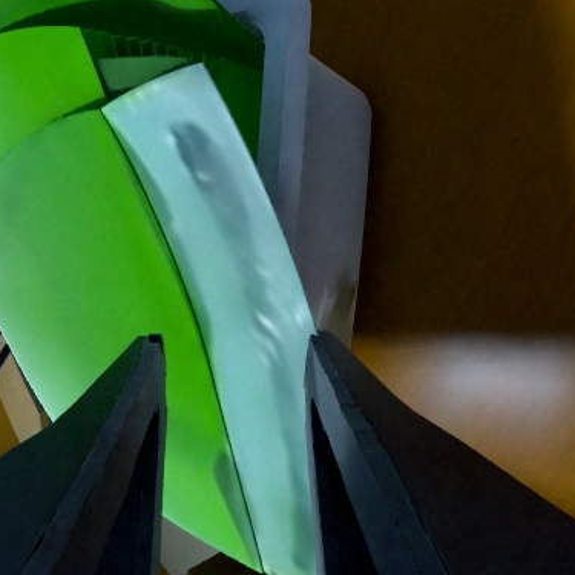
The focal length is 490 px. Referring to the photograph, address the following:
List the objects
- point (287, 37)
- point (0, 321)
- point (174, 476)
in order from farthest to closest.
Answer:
point (0, 321), point (174, 476), point (287, 37)

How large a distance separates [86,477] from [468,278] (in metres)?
0.180

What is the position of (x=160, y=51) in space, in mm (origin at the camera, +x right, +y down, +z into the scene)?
(-39, -73, 136)

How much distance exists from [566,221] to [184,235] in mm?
136

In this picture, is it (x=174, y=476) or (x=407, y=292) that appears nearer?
(x=174, y=476)

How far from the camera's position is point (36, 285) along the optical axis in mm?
199

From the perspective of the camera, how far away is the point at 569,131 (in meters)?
0.151

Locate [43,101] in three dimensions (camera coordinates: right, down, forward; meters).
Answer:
(-0.081, -0.060, 0.141)

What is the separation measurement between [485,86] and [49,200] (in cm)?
17.1

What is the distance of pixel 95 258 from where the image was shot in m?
0.160

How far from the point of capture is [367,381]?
0.077 m

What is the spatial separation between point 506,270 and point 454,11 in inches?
4.15

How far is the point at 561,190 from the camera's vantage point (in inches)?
6.30

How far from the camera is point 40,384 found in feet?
0.848

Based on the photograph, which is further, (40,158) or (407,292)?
(407,292)

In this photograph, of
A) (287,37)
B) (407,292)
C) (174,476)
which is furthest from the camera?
(407,292)

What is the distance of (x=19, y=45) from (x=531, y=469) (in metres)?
0.267

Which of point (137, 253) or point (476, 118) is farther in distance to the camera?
point (476, 118)

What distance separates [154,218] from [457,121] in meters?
0.126

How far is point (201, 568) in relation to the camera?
0.691 feet

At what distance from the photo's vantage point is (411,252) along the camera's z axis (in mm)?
216

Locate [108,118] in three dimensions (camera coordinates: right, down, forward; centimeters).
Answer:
(-4.8, -4.5, 12.0)

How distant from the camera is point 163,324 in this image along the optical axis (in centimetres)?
15.3
